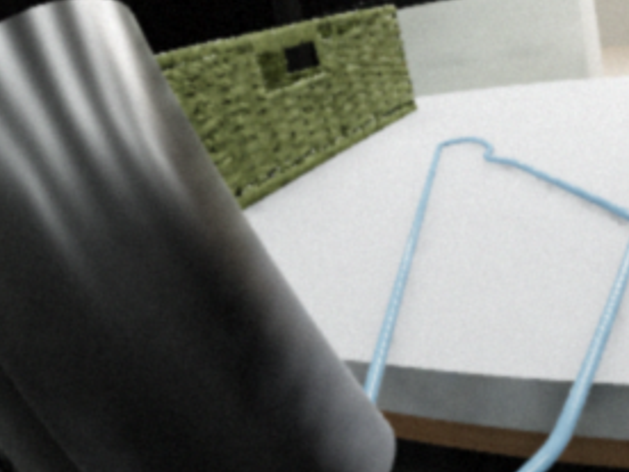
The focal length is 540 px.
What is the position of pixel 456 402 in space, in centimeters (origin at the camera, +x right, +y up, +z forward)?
(4.3, -5.2, 15.7)

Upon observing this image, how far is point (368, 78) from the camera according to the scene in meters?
0.501

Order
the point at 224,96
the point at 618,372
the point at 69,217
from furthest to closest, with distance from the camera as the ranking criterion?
the point at 224,96 → the point at 618,372 → the point at 69,217

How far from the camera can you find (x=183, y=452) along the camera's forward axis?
1.7cm

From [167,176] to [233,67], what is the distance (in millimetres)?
380

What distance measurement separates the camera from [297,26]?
0.426m

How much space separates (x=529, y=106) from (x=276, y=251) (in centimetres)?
30.2

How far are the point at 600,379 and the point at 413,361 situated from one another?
0.059m

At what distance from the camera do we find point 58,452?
0.066 feet

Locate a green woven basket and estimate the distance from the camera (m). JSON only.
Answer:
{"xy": [281, 131], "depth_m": 0.416}

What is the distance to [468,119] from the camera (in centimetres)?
46.5

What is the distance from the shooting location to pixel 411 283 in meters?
0.212

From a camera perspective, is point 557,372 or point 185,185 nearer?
point 185,185

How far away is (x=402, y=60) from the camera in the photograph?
560mm

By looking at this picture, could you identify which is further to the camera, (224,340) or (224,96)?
(224,96)

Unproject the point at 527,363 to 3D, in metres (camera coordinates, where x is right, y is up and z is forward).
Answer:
(0.060, -0.037, 0.142)

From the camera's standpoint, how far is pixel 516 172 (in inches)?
11.75
